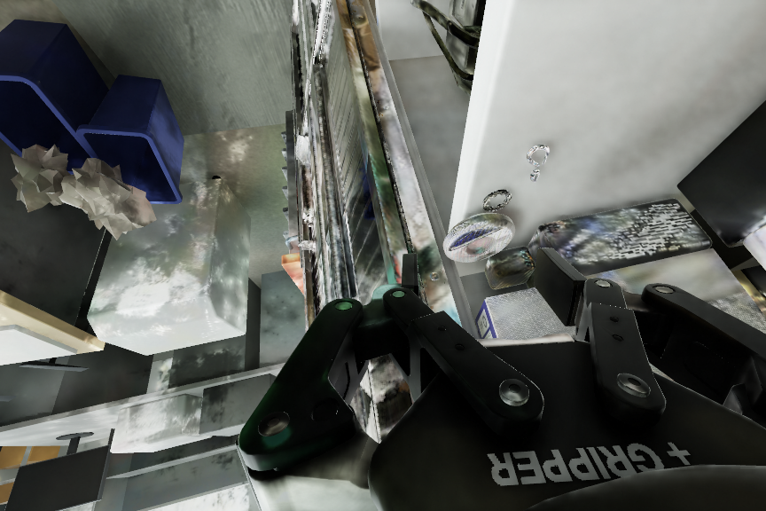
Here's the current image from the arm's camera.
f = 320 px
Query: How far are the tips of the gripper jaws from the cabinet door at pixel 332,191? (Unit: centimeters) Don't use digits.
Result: thirty-three centimetres
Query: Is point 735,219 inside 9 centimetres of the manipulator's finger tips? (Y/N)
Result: N
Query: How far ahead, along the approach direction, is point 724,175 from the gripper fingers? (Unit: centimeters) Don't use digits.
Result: two centimetres
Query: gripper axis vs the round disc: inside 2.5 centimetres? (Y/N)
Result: Y
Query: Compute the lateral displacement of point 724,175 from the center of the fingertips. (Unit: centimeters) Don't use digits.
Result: right: fourteen centimetres
